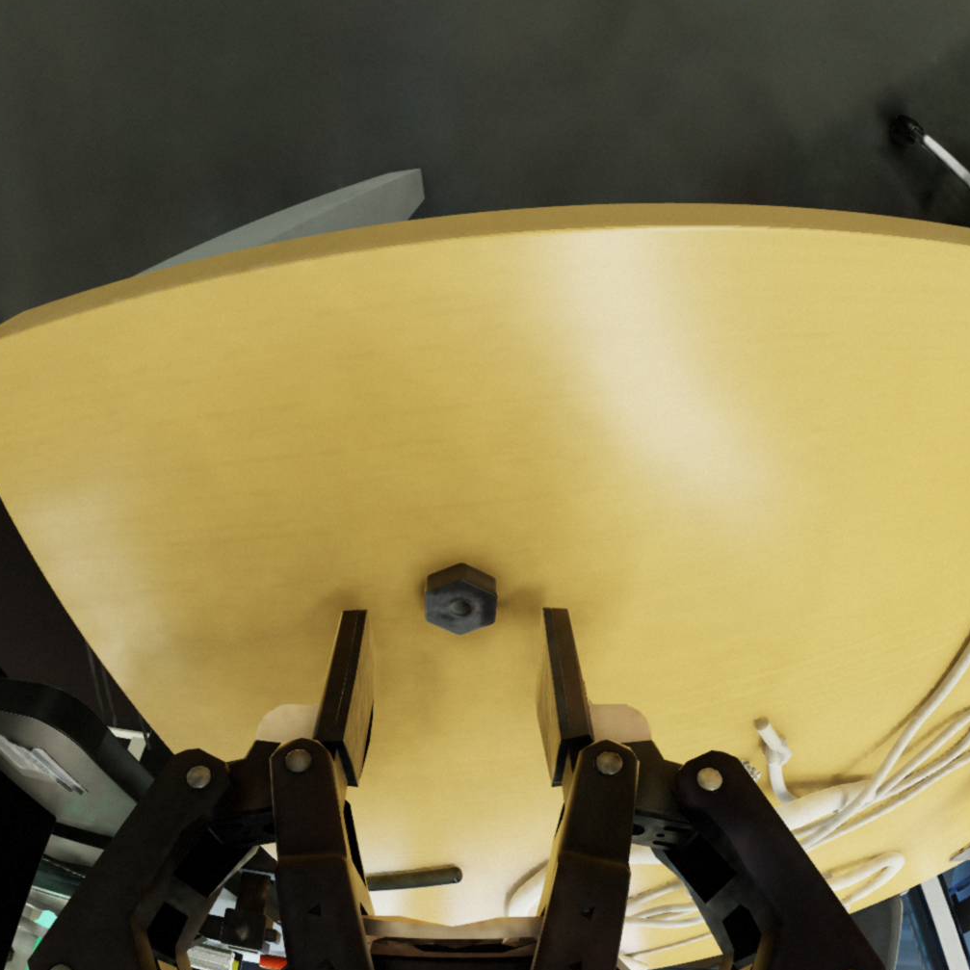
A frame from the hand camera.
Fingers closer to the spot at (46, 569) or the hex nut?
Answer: hex nut
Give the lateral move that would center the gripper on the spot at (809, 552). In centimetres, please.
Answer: right: 9.8
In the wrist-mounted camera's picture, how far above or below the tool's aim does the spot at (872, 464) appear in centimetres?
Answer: up: 4.3
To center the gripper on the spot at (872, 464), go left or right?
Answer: right
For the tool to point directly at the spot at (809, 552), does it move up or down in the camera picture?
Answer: up
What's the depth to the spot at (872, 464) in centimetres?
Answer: 12.3
